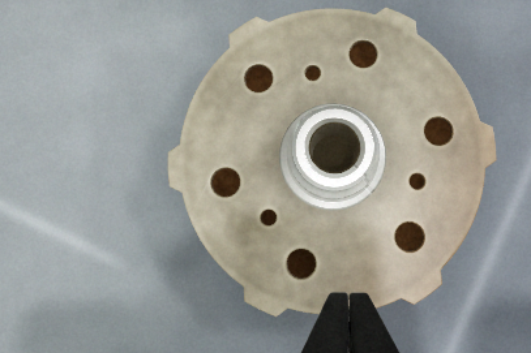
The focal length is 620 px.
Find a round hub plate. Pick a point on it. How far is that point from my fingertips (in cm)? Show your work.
Where the fingertips would meet: pixel (347, 308), depth ≈ 13.9 cm
Round hub plate: pixel (330, 100), depth ≈ 20.0 cm
Ahead = object depth - fingertip depth = 20.0 - 13.9 = 6.1 cm
Right of the fingertips ≈ -0.4 cm
Down from the fingertips ≈ -4.8 cm
Total distance = √(ahead² + right² + down²) = √(6.1² + (-0.4)² + (-4.8)²) = 7.8 cm
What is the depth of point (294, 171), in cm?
17.6
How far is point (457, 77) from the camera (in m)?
0.20
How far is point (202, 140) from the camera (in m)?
0.20
